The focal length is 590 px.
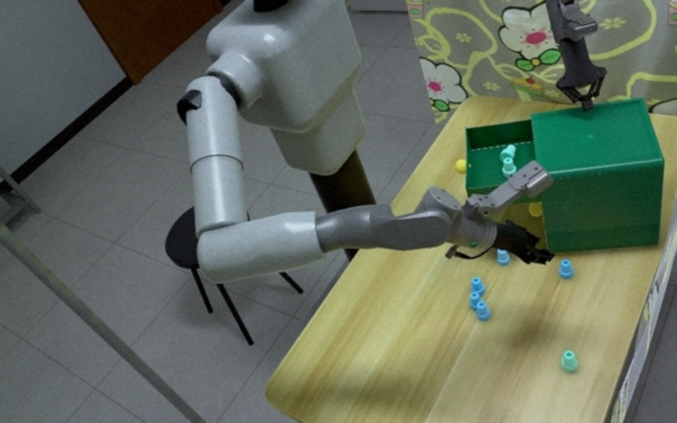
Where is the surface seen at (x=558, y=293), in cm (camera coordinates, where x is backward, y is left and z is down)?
(-116.5, -43.6, 16.1)

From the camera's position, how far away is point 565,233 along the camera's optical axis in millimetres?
1177

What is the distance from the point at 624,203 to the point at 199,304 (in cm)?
183.9

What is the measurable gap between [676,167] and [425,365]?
0.710 m

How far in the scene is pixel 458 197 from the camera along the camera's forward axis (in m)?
1.427

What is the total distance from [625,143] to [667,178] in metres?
0.282

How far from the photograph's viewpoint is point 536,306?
45.64 inches

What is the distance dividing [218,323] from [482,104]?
4.538ft

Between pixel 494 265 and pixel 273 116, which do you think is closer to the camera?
pixel 273 116

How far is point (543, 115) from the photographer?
119.4 cm

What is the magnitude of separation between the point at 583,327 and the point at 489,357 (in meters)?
0.181

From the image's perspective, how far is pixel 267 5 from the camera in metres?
1.096

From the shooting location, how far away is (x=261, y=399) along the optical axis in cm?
207.7

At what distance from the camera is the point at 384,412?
3.615 feet

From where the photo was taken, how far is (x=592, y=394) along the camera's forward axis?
1009mm

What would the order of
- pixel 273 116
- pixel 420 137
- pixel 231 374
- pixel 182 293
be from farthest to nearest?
pixel 420 137
pixel 182 293
pixel 231 374
pixel 273 116

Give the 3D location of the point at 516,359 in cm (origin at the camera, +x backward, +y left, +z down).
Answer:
(-109.6, -33.1, 27.5)

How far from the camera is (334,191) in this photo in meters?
1.397

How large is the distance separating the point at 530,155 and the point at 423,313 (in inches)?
15.64

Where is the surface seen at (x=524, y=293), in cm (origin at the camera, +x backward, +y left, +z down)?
(-118.7, -37.6, 16.6)

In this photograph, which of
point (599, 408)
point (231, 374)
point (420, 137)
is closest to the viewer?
point (599, 408)

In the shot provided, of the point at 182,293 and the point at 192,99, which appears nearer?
the point at 192,99

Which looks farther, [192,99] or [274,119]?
[274,119]
